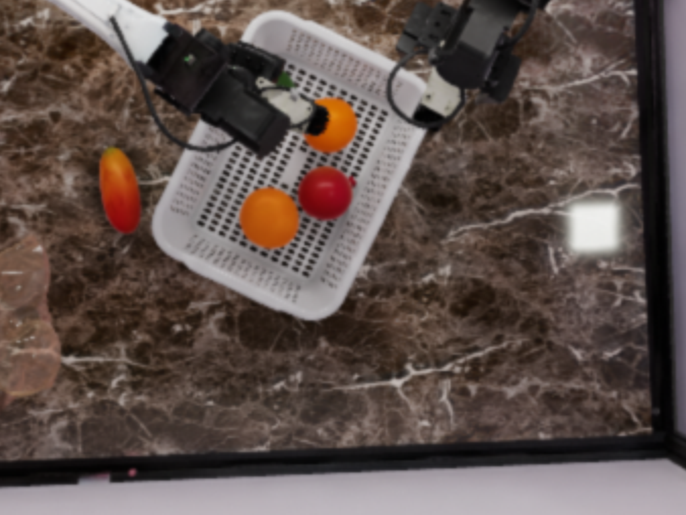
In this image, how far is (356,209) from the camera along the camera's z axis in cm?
171.9

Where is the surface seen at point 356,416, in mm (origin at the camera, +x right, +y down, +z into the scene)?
(19, 217, 1754)

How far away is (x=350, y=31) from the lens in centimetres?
174.1

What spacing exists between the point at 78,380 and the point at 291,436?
11.71 inches

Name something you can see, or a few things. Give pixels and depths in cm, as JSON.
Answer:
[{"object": "grey plastic basket", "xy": [325, 301], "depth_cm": 165.9}, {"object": "orange fake food", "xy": [275, 219], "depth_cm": 167.3}, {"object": "red fake food", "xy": [321, 199], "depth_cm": 166.5}]

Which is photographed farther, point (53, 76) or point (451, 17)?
point (53, 76)

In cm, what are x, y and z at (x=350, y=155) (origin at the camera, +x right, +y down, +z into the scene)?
(1.0, -14.2, 174.5)

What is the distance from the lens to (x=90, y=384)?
1.736 m

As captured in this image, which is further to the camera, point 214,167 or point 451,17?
point 214,167

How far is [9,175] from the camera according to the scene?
172.3 cm

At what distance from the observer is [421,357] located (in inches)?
69.17

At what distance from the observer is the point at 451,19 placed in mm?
1428

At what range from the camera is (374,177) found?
1748mm

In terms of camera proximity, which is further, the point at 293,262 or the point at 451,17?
the point at 293,262

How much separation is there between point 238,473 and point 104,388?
218 mm

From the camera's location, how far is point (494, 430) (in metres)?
1.764

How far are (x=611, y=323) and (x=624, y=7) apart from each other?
448 millimetres

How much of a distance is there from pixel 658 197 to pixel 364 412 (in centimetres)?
52.3
